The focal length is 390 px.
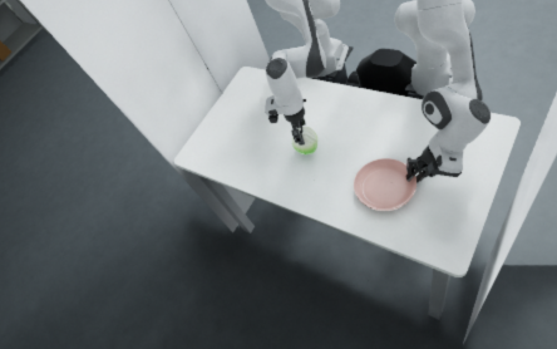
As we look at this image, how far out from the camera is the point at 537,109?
217.4 centimetres

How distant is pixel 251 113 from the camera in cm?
171.6

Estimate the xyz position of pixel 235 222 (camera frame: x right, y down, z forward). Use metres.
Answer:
(-0.255, 0.284, 2.284)

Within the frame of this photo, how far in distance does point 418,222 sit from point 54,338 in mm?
2189

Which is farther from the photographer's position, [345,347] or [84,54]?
[345,347]

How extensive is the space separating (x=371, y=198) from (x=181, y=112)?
34.48 inches

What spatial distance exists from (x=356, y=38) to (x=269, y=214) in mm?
1507

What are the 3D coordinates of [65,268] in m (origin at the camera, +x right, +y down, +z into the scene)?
(-1.395, 0.614, 2.515)

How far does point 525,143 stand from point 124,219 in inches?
95.56

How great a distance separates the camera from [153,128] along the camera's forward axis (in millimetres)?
1564

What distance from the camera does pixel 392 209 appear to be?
49.69 inches

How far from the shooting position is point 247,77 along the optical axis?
1.85 m

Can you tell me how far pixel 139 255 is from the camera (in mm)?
2402

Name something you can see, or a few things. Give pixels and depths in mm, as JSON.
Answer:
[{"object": "pink plate", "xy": [376, 177], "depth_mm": 1367}]

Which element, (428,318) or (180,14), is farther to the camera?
(428,318)

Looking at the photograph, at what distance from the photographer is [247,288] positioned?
2088 mm

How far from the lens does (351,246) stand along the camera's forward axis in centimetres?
205.1

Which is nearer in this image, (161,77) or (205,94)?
(161,77)
